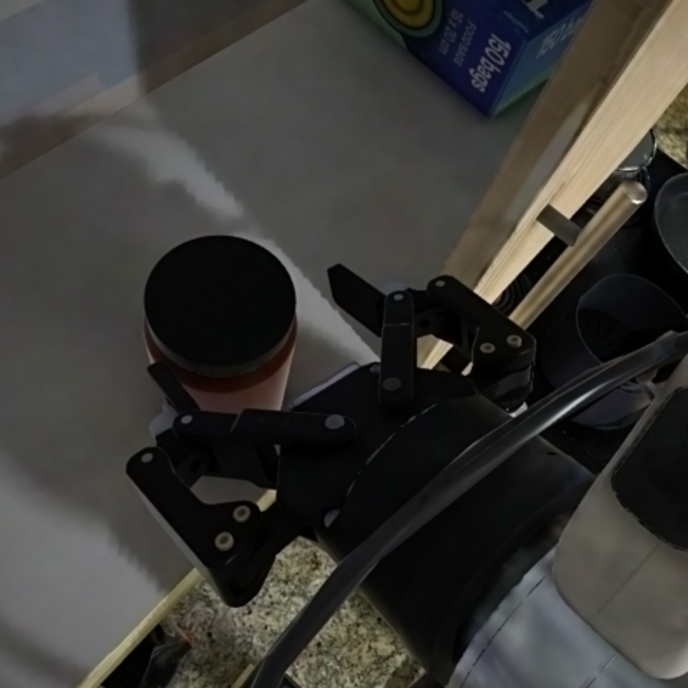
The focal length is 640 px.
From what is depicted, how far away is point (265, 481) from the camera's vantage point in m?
0.24

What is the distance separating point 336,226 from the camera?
0.46 metres

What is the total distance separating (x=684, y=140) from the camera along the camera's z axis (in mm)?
1547

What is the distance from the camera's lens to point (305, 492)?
204 millimetres

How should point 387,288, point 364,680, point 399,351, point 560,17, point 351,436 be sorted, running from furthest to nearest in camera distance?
point 364,680 > point 560,17 > point 387,288 > point 399,351 > point 351,436

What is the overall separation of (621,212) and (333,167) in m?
0.26

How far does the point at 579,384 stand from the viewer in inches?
5.24

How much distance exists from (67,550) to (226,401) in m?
0.13

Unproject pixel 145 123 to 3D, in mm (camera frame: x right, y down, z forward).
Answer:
(-146, -162, 470)

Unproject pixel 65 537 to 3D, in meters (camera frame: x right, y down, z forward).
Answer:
(-0.149, 0.103, 0.342)

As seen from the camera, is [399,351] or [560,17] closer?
[399,351]

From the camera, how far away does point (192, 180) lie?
1.493ft

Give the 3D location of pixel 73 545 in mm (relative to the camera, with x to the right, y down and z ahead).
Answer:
(-144, 107, 341)

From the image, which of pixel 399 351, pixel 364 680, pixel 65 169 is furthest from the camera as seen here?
pixel 364 680

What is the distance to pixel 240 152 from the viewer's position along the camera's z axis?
473mm

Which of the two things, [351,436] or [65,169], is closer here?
[351,436]

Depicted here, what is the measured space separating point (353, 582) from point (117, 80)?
42.8 cm

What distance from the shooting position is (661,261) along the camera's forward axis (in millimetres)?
1299

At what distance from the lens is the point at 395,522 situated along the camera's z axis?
130 mm

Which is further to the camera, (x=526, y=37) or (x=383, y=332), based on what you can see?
(x=526, y=37)

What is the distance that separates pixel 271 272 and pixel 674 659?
216 mm

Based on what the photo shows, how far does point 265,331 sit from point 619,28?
0.17m
